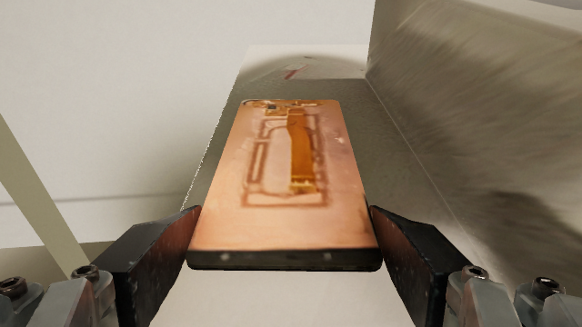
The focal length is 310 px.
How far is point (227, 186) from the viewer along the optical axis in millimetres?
146

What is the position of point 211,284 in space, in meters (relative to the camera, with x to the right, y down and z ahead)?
(-0.028, 0.043, 0.108)

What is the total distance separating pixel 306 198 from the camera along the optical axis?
0.139 m

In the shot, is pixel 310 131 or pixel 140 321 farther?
pixel 310 131

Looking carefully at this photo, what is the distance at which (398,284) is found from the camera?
0.318 ft

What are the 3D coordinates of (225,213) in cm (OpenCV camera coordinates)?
(-2.8, 2.2, 13.1)

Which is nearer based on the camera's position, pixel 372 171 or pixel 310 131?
pixel 372 171

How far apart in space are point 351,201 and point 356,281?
38 mm

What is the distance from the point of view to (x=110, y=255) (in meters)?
0.081

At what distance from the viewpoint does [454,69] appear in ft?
0.415

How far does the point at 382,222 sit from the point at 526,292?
0.052 meters

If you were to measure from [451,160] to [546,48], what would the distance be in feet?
0.183

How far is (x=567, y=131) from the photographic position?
0.250 feet

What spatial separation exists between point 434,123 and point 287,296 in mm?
102

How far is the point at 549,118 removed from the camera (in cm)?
8.2

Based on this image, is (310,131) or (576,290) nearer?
(576,290)

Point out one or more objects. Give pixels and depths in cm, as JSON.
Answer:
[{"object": "copper rectangular slab", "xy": [280, 188], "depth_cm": 14.5}]

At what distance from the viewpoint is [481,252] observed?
11.1 cm
